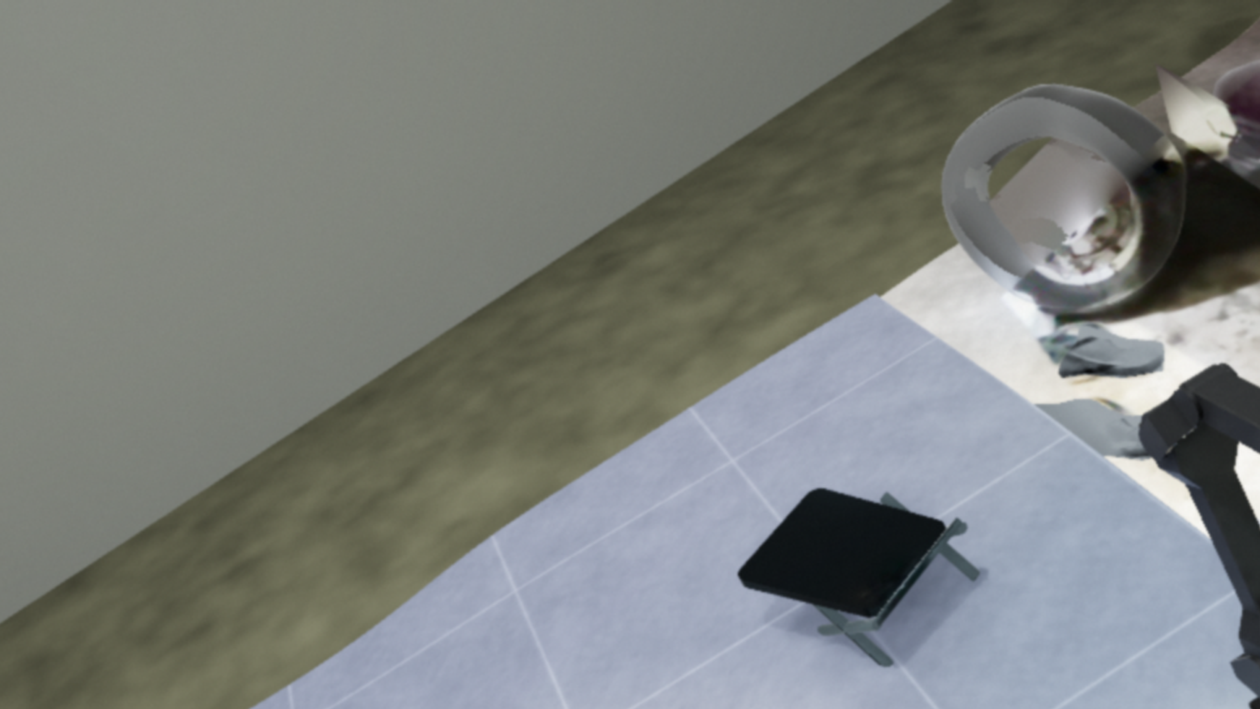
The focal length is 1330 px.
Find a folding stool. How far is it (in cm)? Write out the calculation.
Pixel: (822, 568)
Edge pixels: (820, 634), (901, 504)
Size in the image = √((901 − 820)² + (634 − 504)²) = 153 px
True size ≈ 20.2 cm
Distance from the camera = focal length × true size / size in the image = 1330 × 20.2 / 153 = 175.6 cm
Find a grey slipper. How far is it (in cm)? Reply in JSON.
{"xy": [1098, 360], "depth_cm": 223.1}
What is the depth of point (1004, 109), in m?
2.433
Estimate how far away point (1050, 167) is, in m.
2.387
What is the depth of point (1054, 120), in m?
2.270
